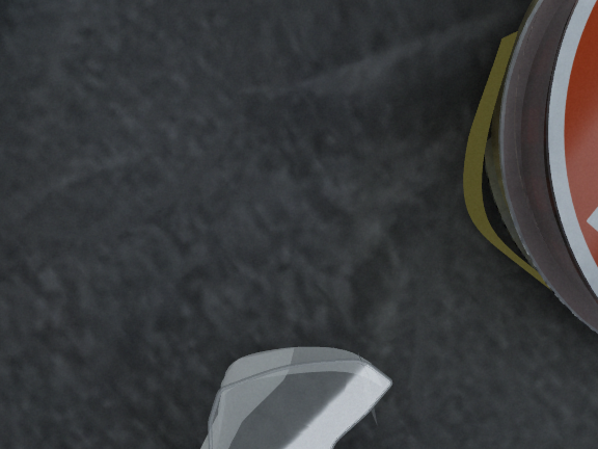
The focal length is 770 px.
**Question:** How far is the clear tape roll at column 281, row 407 from me, looking through this camera?
**Answer:** approximately 153 millimeters

**Question:** How far is it from the spot at pixel column 186, row 20 over to the clear tape roll at column 281, row 407?
**Answer:** approximately 85 millimeters

**Question:** Looking at this photo, what's the depth of the spot at pixel column 39, row 187?
**Answer:** approximately 170 millimeters

